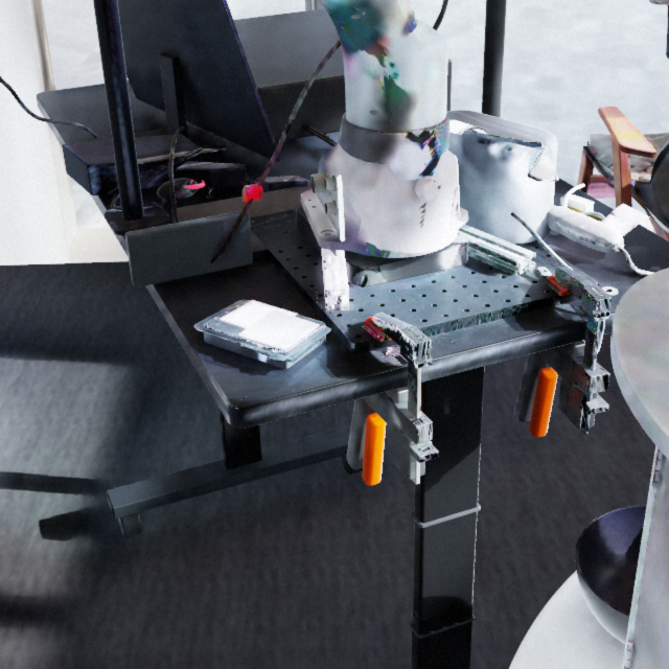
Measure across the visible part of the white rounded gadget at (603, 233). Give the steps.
Physical size ≈ 3.2 cm
Edges: (596, 249), (608, 225)
Apparent size = sqrt((608 - 596)^2 + (249 - 225)^2) = 27 px
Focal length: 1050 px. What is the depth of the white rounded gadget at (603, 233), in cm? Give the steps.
Distance from the camera = focal length * physical size / apparent size = 1050 * 3.2 / 27 = 124.4 cm
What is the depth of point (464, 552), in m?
1.325
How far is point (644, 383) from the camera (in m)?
0.537
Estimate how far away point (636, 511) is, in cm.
104.7
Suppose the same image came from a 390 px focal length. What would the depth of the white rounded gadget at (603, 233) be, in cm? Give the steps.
Distance from the camera = focal length * physical size / apparent size = 390 * 3.2 / 27 = 46.2 cm
